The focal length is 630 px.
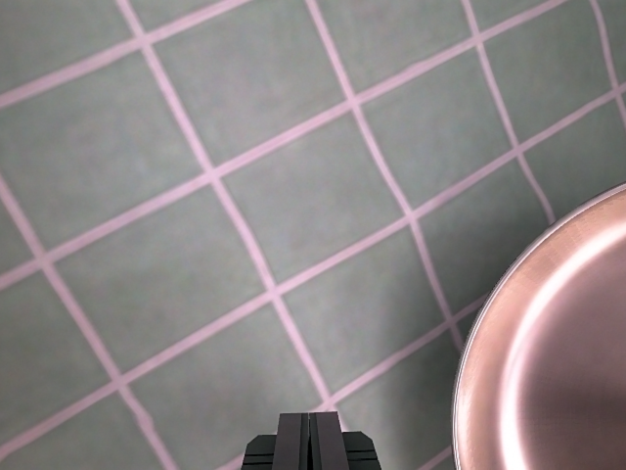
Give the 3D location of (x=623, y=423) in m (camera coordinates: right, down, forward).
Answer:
(0.085, 0.052, 0.173)

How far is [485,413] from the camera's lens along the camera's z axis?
0.573 ft

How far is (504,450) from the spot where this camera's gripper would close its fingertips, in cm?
6.4

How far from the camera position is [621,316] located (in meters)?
0.171

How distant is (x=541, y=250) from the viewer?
16.3 cm

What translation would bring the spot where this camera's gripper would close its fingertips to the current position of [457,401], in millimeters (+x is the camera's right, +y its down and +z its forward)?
(39, -8, 24)

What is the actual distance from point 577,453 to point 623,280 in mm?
50

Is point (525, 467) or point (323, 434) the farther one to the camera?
point (525, 467)

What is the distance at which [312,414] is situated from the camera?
14.5cm

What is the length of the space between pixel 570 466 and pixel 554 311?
0.146 ft

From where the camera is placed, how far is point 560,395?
176 mm

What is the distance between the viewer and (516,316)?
0.171m

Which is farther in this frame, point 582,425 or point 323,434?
point 582,425

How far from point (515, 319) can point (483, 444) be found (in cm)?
3.6

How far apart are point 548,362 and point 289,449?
3.39 inches

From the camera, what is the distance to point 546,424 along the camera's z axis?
177mm

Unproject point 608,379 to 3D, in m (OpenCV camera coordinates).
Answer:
(0.081, 0.040, 0.173)

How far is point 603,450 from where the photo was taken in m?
0.175

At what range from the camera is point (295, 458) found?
0.399 feet

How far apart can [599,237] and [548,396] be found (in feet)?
0.153

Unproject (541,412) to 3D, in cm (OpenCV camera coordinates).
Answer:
(6.4, 5.0, 17.7)

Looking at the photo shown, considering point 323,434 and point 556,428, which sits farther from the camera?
point 556,428
